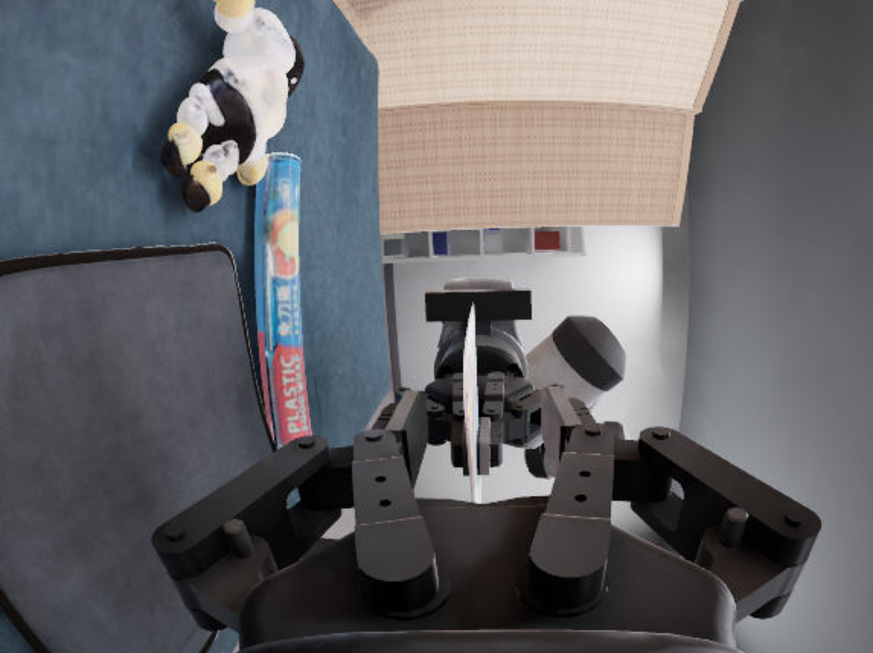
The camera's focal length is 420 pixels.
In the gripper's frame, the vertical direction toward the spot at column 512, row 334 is down.
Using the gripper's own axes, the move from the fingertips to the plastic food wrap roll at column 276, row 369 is 7.6in to the left, 2.1in down and 7.9in forward.
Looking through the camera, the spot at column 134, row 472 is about 6.9in away.
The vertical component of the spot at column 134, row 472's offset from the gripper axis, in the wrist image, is 2.6in down.
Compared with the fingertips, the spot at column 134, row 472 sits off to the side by 8.5in to the left.
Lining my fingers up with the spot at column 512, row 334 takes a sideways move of 1.1in to the right.
